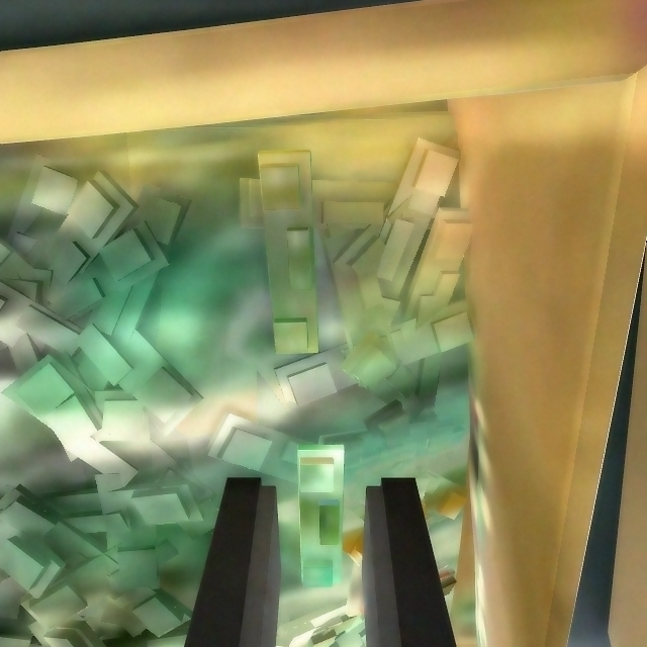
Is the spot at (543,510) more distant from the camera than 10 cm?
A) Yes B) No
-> B
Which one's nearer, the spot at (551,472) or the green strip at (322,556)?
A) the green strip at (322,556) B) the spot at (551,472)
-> B
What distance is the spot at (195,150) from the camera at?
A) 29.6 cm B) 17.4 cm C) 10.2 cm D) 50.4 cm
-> C
